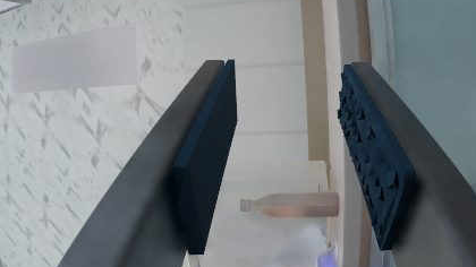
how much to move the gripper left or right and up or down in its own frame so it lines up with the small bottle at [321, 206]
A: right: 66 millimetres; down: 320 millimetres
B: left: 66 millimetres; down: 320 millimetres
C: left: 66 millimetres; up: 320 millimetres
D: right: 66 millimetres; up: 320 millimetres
A
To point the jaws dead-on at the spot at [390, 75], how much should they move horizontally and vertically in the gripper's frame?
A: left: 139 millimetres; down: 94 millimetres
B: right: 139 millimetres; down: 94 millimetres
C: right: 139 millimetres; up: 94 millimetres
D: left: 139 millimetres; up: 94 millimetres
B
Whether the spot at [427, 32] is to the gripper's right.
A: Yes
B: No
A
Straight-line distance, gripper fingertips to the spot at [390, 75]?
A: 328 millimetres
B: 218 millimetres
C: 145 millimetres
A
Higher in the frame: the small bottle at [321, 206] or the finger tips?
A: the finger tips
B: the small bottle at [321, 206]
A
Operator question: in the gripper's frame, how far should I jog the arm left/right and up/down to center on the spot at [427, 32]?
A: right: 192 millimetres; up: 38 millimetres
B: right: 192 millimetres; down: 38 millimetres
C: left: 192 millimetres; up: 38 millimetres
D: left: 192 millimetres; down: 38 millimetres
B
